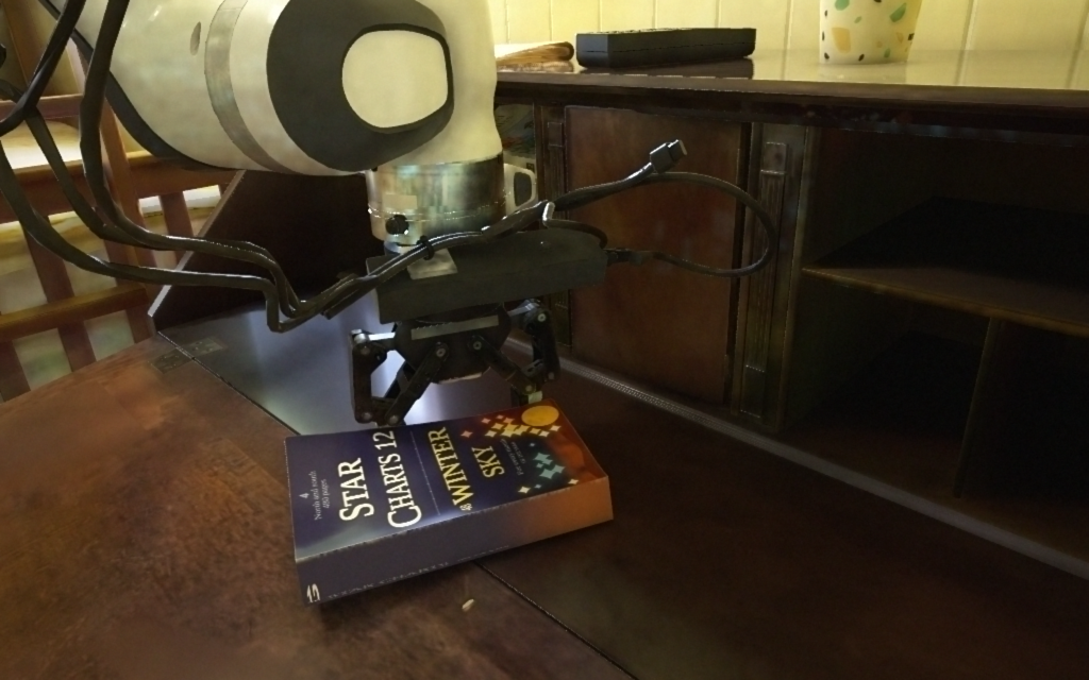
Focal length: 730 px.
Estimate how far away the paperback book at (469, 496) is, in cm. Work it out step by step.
Actual span ≈ 19.2 cm
Endpoints: (292, 522), (608, 476)
Span in pixels = √((608 - 292)² + (522 - 476)²) = 319 px
Depth = focal length · actual span / span in pixels = 730 · 19.2 / 319 = 43.9 cm
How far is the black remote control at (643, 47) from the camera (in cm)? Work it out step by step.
Actual span ≈ 16.0 cm
Endpoints: (575, 52), (755, 41)
Span in pixels = √((755 - 575)² + (52 - 41)²) = 180 px
Depth = focal length · actual span / span in pixels = 730 · 16.0 / 180 = 64.9 cm
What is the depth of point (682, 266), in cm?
46.4
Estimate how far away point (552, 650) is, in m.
0.377
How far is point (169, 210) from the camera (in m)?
1.234
